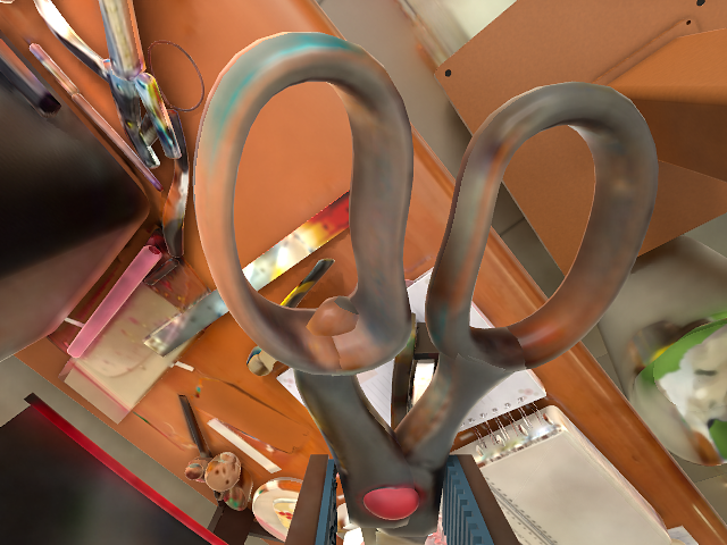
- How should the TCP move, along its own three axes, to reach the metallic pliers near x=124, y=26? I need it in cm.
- The fingertips will meet the metallic pliers near x=124, y=26 after a gripper-frame move of 16.9cm to the left, 21.8cm up and 15.7cm forward.
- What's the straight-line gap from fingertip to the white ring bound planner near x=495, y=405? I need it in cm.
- 27.1cm.
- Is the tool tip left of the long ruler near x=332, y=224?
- nope
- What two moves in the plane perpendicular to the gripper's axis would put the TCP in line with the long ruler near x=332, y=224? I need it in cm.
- The gripper should go 3.5cm to the left and 8.8cm up.
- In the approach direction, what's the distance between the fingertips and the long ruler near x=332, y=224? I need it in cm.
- Approx. 21.1cm.
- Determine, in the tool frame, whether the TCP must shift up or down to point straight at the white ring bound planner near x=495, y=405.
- Go down.
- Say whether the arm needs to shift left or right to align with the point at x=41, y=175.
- Left for the point at x=41, y=175.
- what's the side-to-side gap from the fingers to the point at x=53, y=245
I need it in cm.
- Should be 21.2cm to the left.
